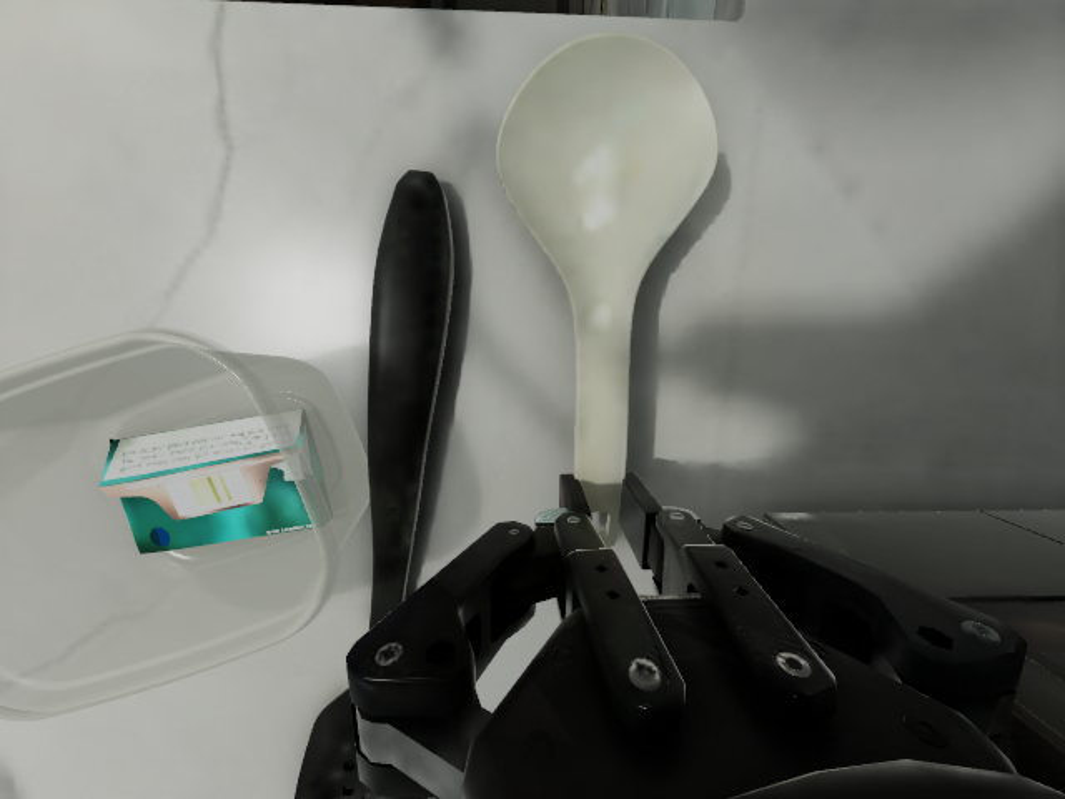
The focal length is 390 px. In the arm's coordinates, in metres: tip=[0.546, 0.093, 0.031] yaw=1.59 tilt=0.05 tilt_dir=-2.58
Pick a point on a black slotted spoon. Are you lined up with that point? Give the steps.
Black slotted spoon: pixel (400, 380)
Going straight down, the gripper lands at: (585, 469)
Gap right in the image ≈ -0.084 m
Gap up in the image ≈ 0.048 m
Image right, in the arm's axes = (cos(yaw), sin(yaw)) = (cos(1.59), sin(1.59)) = (-0.019, 1.000)
Image up, in the arm's axes = (-sin(yaw), cos(yaw)) = (-1.000, -0.019)
Move = gap right × image right + gap up × image up = -0.084 × (-0.019, 1.000) + 0.048 × (-1.000, -0.019) = (-0.046, -0.085) m
Goal = tip + move = (0.546, 0.093) + (-0.046, -0.085) = (0.500, 0.008) m
Distance to move = √((-0.046)² + (-0.085)²) = 0.097 m
Lined up (within 0.02 m)? 0.097 ≥ 0.02, so no
